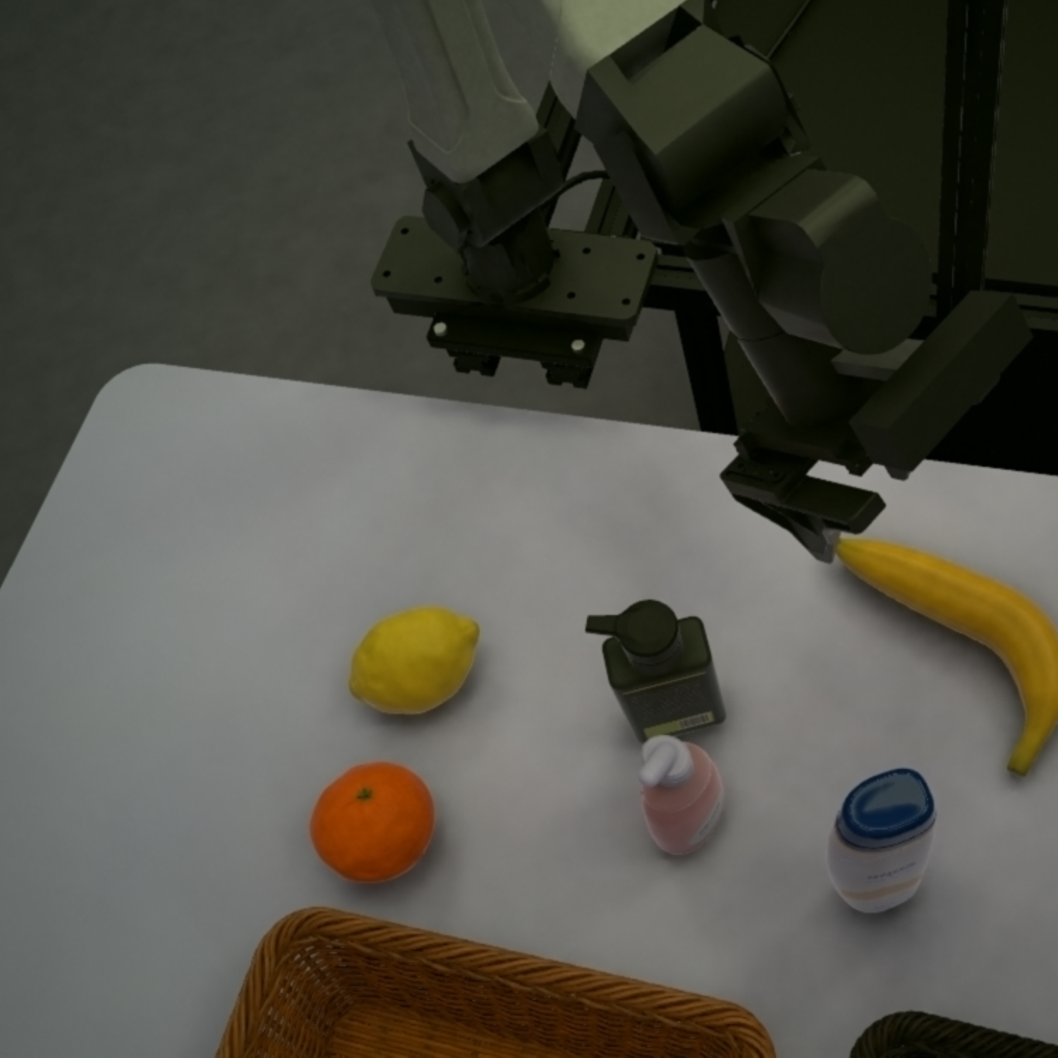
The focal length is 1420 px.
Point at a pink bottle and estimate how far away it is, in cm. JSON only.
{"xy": [684, 814], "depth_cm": 80.5}
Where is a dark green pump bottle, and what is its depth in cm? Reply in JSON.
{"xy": [659, 713], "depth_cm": 85.5}
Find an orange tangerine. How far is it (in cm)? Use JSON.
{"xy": [381, 800], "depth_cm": 83.5}
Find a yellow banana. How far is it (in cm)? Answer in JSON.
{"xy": [1030, 656], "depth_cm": 85.7}
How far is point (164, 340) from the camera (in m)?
2.077
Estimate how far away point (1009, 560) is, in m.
0.929
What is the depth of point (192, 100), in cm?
232.3
